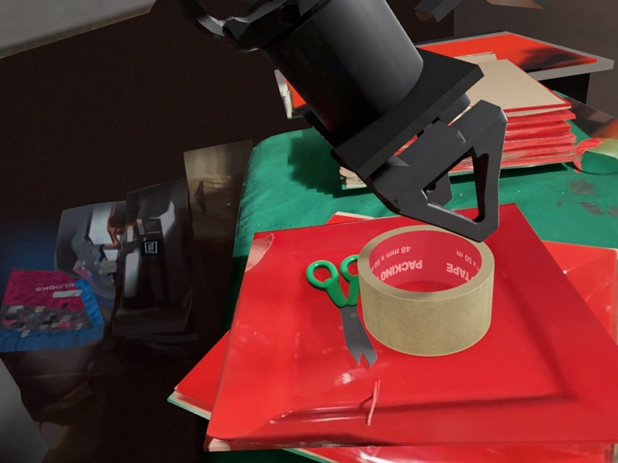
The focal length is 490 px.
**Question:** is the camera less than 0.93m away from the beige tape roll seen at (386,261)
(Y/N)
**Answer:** Y

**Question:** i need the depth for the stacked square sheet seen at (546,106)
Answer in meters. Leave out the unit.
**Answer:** 0.530

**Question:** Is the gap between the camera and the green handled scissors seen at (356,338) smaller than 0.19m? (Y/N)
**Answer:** N

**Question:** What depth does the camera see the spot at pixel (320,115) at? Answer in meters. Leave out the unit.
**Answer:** 0.237

